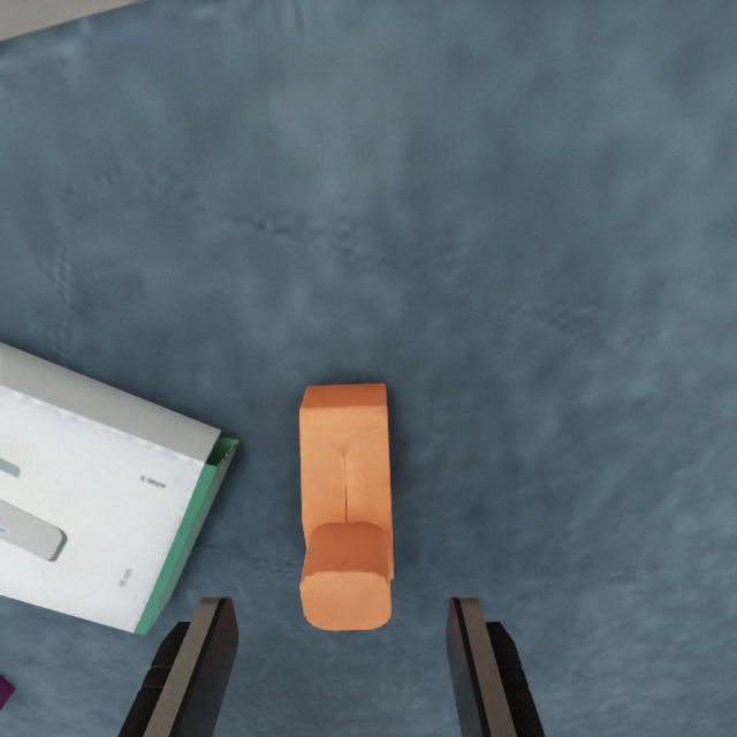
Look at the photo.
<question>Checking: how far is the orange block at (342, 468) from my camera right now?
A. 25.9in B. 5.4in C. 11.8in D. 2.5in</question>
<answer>B. 5.4in</answer>
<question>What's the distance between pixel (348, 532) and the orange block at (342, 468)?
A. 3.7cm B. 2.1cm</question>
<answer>B. 2.1cm</answer>
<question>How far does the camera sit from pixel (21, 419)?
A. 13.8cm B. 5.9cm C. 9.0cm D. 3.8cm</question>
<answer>A. 13.8cm</answer>
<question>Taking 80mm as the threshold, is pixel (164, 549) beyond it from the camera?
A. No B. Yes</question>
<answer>B. Yes</answer>
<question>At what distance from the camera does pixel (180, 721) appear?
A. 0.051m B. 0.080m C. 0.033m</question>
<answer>B. 0.080m</answer>
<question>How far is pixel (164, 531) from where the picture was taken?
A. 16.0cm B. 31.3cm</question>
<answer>A. 16.0cm</answer>
